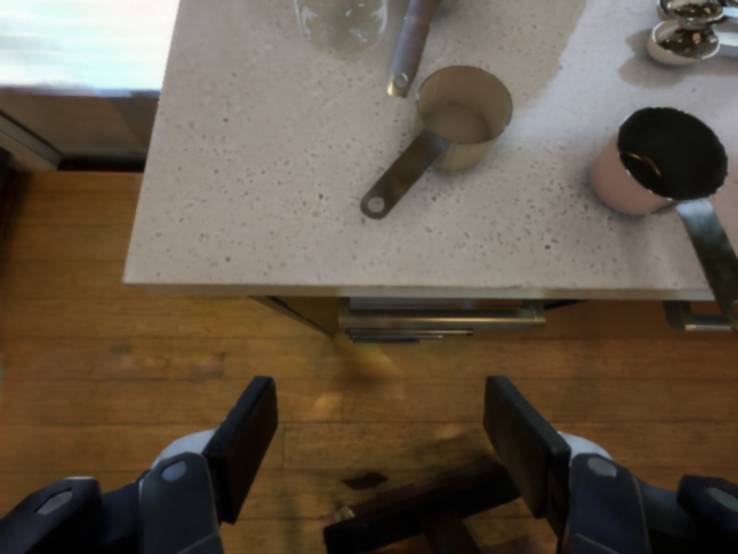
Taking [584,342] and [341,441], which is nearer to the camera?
[341,441]

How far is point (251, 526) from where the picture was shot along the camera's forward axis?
929 millimetres

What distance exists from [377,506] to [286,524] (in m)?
0.282

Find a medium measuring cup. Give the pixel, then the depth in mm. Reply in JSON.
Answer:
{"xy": [677, 157], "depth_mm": 190}

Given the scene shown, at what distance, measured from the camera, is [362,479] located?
0.966 m

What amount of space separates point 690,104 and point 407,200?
8.56 inches

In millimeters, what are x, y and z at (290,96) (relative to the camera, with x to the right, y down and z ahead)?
(-54, -124, 210)

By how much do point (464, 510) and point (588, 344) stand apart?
0.708 metres

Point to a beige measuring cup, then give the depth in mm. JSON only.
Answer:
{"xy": [465, 106], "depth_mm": 208}

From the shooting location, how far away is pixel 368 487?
961 millimetres

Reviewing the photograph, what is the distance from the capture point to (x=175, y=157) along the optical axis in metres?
0.197

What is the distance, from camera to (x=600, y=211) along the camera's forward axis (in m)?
0.195

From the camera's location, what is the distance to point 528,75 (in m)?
0.219

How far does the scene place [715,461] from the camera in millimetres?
1003

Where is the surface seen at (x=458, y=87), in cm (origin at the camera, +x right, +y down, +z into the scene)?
(5.7, -12.2, 19.6)

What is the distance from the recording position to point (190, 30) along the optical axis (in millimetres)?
222

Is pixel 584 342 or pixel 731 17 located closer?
pixel 731 17

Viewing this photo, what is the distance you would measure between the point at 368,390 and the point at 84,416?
924mm
